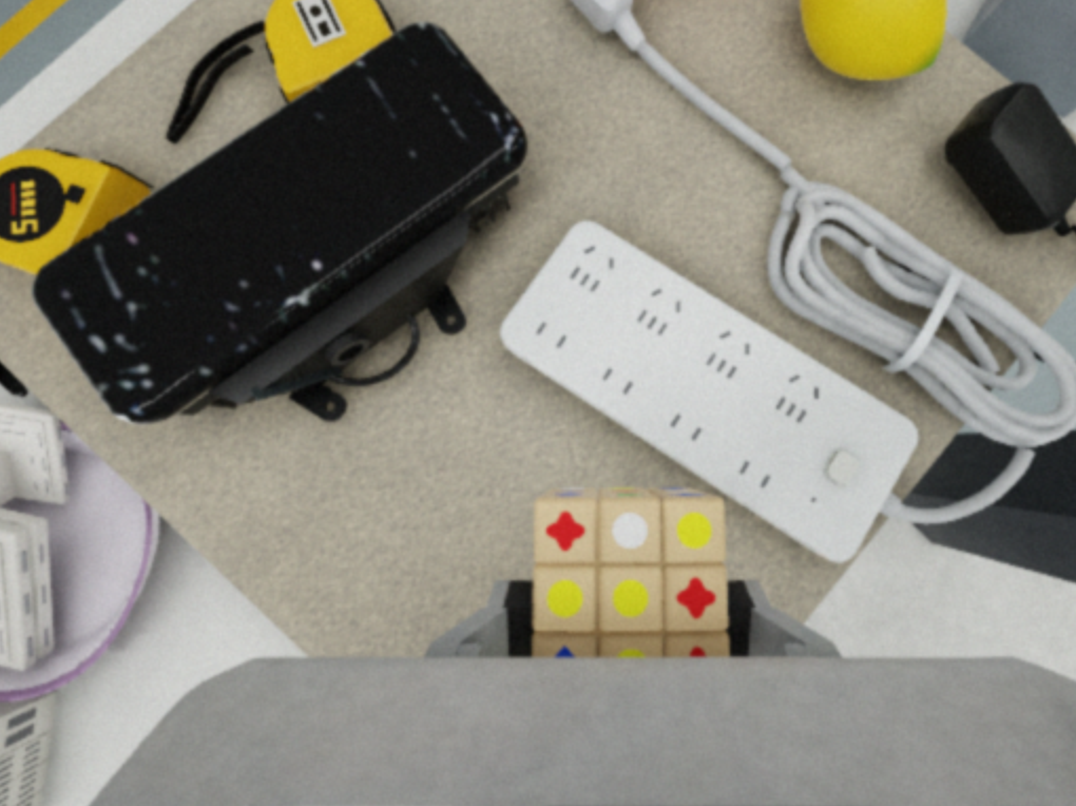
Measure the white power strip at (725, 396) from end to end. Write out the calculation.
Physical size ≈ 22.8 cm
Opposite edges: (538, 272), (898, 510)
Size in pixels = √((898 - 538)² + (510 - 272)²) = 432 px
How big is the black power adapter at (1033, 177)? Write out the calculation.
Physical size ≈ 9.1 cm
Opposite edges: (976, 103), (1069, 224)
Size in pixels = √((1069 - 976)² + (224 - 103)²) = 153 px
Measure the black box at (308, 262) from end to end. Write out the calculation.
Physical size ≈ 22.7 cm
Opposite edges: (103, 400), (520, 122)
Size in pixels = √((520 - 103)² + (400 - 122)²) = 501 px
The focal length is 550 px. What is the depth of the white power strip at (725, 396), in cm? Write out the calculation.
Distance from the camera = focal length × physical size / size in pixels = 550 × 22.8 / 432 = 29.0 cm
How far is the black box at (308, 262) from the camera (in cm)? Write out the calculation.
Distance from the camera = focal length × physical size / size in pixels = 550 × 22.7 / 501 = 24.9 cm
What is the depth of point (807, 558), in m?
0.30
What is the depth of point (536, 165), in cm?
32.8
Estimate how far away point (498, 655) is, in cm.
16.0
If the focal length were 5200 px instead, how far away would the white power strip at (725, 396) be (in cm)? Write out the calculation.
Distance from the camera = focal length × physical size / size in pixels = 5200 × 22.8 / 432 = 274.4 cm
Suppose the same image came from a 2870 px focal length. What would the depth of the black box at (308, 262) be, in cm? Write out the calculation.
Distance from the camera = focal length × physical size / size in pixels = 2870 × 22.7 / 501 = 130.0 cm
